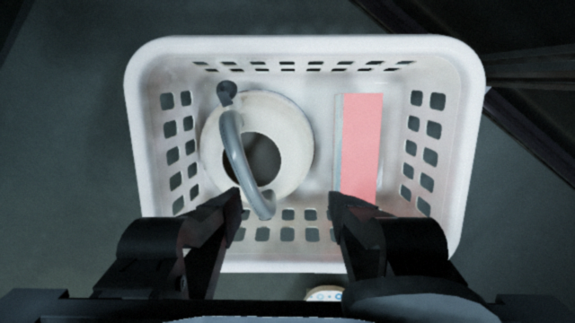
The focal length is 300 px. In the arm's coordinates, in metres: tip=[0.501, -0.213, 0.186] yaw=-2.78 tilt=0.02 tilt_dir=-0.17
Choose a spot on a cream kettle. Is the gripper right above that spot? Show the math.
Cream kettle: at (243, 143)
Going straight down, the gripper lands at: (289, 152)
Gap right in the image ≈ -0.052 m
Gap up in the image ≈ -0.004 m
Image right, in the arm's axes = (cos(yaw), sin(yaw)) = (cos(-2.78), sin(-2.78)) = (-0.935, -0.354)
Image up, in the arm's axes = (-sin(yaw), cos(yaw)) = (0.354, -0.935)
Move = gap right · image right + gap up · image up = -0.052 · (-0.935, -0.354) + (-0.004) · (0.354, -0.935) = (0.047, 0.022) m
Target = tip + move = (0.501, -0.213) + (0.047, 0.022) = (0.548, -0.191) m
Length of the move = √(0.047² + 0.022²) = 0.052 m
Lined up (within 0.02 m)? 0.052 ≥ 0.02, so no
